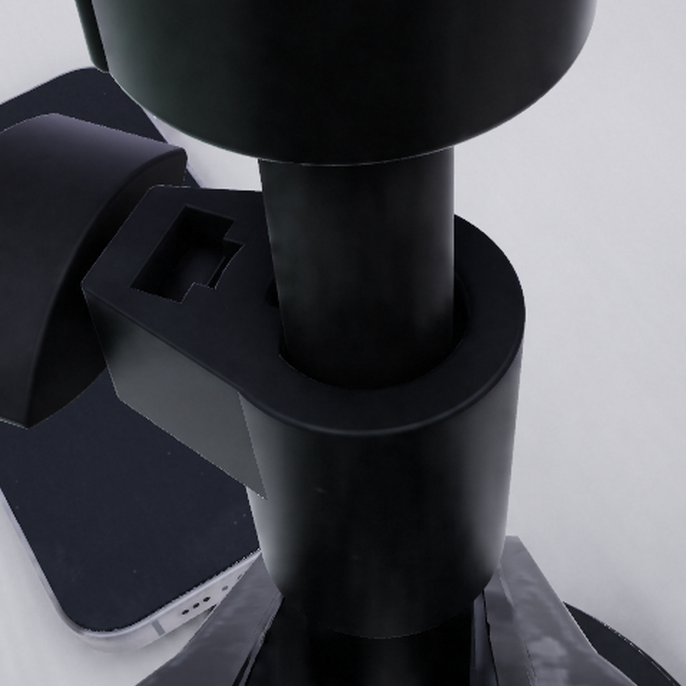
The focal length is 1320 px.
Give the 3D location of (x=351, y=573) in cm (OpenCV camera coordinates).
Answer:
(0.1, 1.7, 9.9)

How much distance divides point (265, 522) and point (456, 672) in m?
0.03

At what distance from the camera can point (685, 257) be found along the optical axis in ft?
0.96

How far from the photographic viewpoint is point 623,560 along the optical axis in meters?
0.25

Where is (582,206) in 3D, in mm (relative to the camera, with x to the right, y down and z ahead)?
(56, -32, 306)

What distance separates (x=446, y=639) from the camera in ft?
0.39

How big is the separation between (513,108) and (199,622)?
0.20 m

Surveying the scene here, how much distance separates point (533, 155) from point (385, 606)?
22.9 centimetres

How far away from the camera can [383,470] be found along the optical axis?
0.287ft

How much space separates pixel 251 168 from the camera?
32.5 centimetres

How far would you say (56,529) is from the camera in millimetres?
257

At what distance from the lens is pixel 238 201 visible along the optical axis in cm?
9.8

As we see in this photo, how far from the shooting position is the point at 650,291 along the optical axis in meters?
0.29

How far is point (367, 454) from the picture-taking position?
8.6cm

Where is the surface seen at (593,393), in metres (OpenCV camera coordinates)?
(0.053, 0.011, 0.273)
